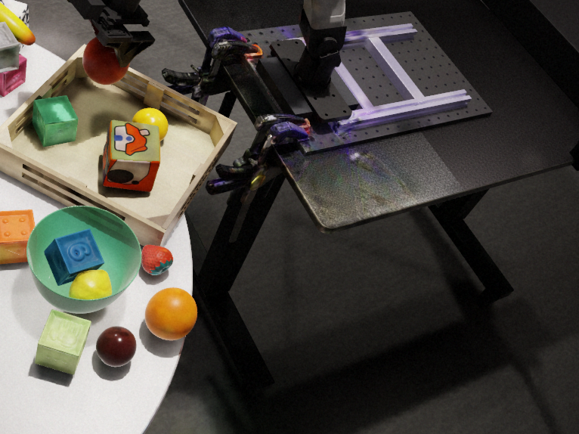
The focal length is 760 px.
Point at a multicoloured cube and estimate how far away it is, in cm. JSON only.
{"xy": [125, 162], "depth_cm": 114.9}
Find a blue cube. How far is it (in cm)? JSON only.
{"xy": [79, 254], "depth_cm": 104.4}
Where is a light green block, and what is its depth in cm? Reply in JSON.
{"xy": [58, 339], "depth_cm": 97.3}
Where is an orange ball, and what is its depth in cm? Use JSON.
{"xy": [162, 308], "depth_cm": 102.7}
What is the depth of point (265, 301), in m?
2.060
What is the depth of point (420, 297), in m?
2.220
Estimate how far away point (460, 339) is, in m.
2.167
